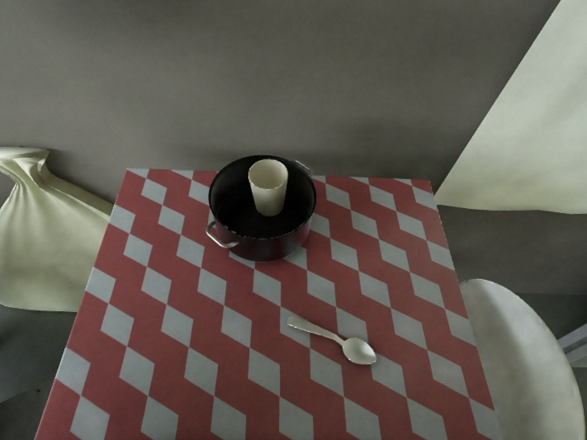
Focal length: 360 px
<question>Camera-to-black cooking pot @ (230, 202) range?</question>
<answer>Approx. 66.9 cm</answer>
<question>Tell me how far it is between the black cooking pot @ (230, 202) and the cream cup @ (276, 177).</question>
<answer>Approx. 10.0 cm</answer>
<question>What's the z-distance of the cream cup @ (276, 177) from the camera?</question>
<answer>Approx. 64.2 cm</answer>
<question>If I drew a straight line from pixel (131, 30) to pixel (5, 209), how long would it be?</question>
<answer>Approx. 62.3 cm</answer>
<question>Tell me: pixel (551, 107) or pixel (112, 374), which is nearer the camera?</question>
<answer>Pixel (112, 374)</answer>
